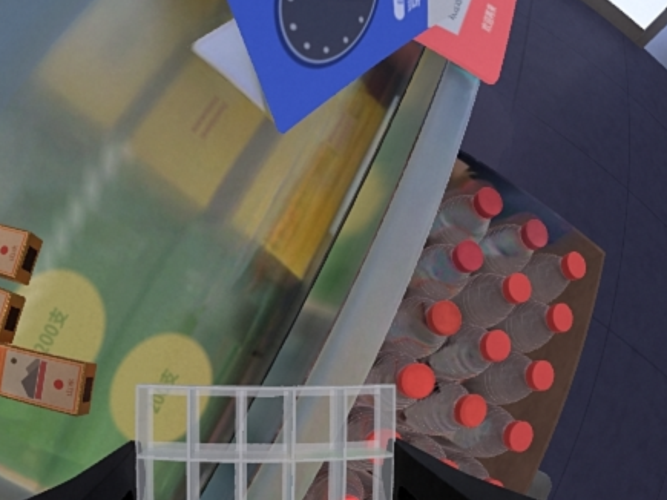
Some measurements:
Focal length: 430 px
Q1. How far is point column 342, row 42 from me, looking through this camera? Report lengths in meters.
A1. 0.151

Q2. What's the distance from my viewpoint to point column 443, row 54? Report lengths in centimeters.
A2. 18.9

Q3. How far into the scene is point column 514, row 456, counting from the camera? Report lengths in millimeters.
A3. 399

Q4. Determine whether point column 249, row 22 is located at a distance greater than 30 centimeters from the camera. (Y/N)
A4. N

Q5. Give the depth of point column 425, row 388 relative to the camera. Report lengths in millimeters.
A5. 359

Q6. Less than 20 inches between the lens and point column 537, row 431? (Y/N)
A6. Y

